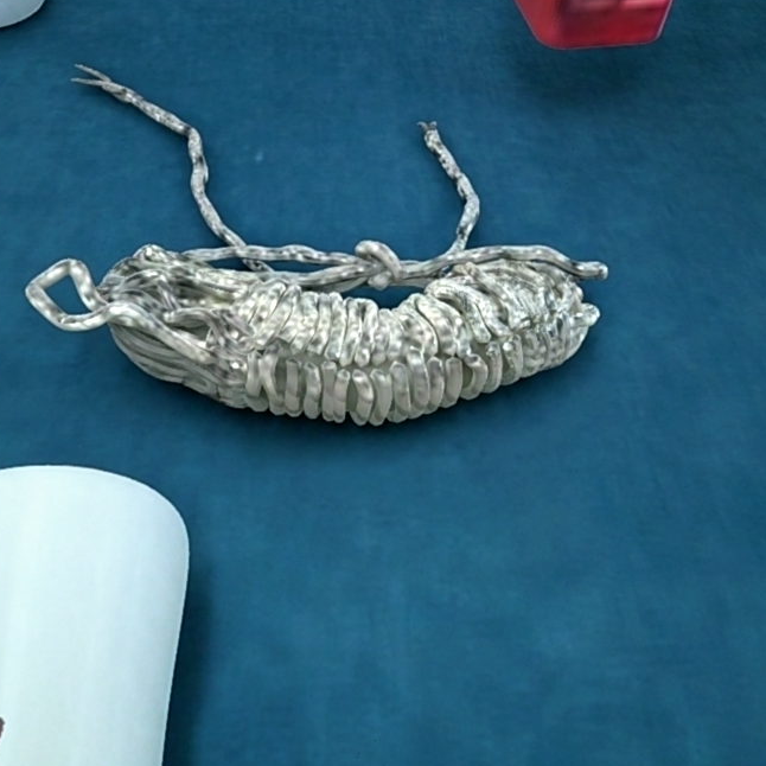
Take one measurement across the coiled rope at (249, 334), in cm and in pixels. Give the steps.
Physical size ≈ 16.0 cm
Opposite edges: (60, 328), (578, 347)
Apparent size = √((578 − 60)² + (347 − 328)²) = 518 px
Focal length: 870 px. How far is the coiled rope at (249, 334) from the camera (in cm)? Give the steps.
Depth = focal length × physical size ÷ apparent size = 870 × 16.0 ÷ 518 = 26.9 cm
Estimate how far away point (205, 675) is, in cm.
23.3
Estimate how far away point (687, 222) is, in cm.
36.2
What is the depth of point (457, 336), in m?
0.265
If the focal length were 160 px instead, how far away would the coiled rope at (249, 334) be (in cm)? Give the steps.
Depth = focal length × physical size ÷ apparent size = 160 × 16.0 ÷ 518 = 4.9 cm
